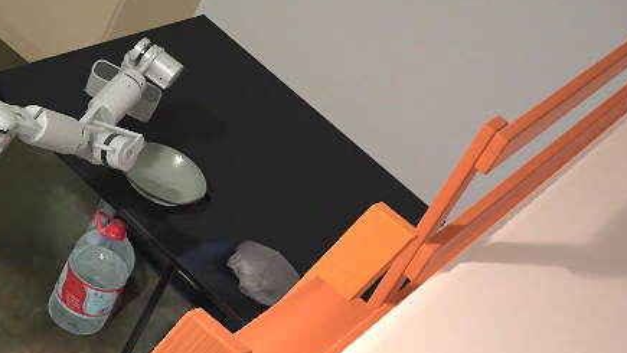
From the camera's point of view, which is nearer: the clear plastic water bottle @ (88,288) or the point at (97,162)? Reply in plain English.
Between the point at (97,162) and the clear plastic water bottle @ (88,288), the nearer to the camera turns out to be the point at (97,162).
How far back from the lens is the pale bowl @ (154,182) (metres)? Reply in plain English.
Seen from the camera, the pale bowl @ (154,182) lies at a depth of 3.31 m.
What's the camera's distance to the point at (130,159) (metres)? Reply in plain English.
The range from the camera to the point at (130,159) is 2.88 m.
